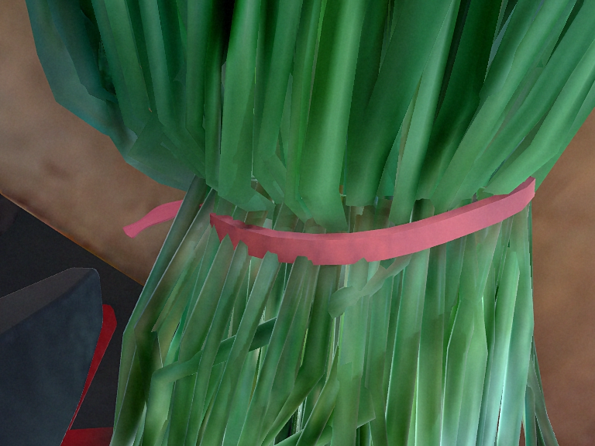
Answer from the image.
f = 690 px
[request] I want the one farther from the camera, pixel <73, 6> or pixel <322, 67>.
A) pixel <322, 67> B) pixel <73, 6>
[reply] B)
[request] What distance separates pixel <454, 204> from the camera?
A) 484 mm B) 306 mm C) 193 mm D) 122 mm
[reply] D)
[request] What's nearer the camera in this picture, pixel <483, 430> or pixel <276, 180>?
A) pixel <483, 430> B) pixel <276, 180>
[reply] B)
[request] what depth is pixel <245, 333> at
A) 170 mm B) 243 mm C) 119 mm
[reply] C)
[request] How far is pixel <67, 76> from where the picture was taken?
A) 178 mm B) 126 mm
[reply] B)
